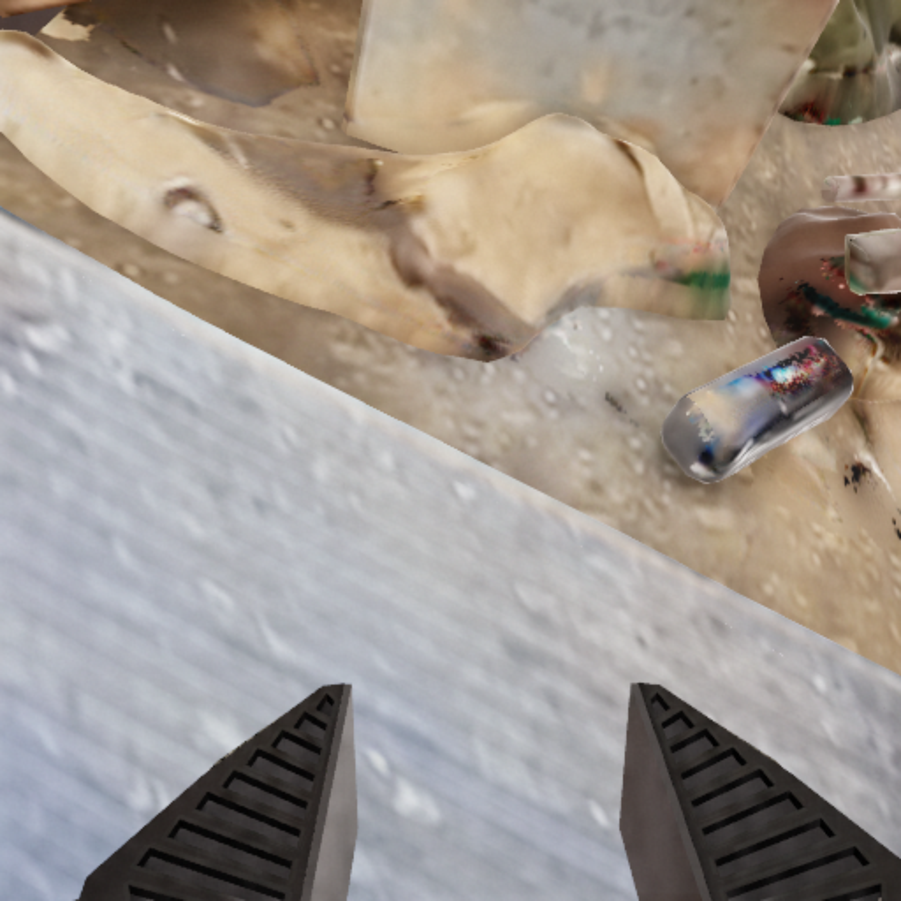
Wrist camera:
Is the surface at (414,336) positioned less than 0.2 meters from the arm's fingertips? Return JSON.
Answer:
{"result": false}
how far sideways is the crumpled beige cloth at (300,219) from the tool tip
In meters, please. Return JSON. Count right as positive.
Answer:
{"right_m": -0.074}
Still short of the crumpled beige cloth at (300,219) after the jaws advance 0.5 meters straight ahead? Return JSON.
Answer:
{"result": false}
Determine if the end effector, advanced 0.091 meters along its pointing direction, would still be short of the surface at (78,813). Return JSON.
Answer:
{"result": false}
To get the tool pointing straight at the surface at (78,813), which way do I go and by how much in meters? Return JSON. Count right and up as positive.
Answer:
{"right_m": -0.099, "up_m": -0.072}
